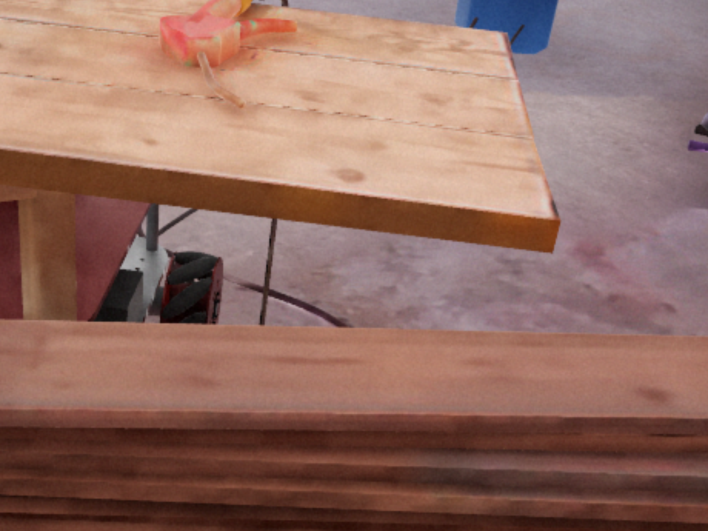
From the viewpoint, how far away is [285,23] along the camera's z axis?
0.840 metres

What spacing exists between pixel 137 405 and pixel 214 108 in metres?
0.279

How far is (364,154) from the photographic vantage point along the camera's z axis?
2.172 ft

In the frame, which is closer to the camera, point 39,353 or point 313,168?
point 39,353

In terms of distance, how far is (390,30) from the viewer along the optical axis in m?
0.908

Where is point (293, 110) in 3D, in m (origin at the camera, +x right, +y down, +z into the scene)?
(-0.042, -0.107, 0.716)

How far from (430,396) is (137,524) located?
0.541ft

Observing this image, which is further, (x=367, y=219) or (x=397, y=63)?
(x=397, y=63)

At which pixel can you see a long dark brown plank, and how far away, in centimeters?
(582, 467), 52.4 centimeters

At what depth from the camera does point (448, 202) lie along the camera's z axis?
0.614m

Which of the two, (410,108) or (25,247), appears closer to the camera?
(410,108)

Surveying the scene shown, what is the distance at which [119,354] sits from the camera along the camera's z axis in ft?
1.695

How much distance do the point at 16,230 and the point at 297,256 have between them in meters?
0.806

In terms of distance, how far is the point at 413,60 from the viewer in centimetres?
84.2

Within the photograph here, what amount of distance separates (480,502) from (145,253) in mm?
1262

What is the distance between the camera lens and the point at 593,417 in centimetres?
52.5

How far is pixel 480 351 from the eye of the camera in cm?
56.3

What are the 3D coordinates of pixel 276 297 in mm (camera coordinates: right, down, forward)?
(-144, 60, 1915)
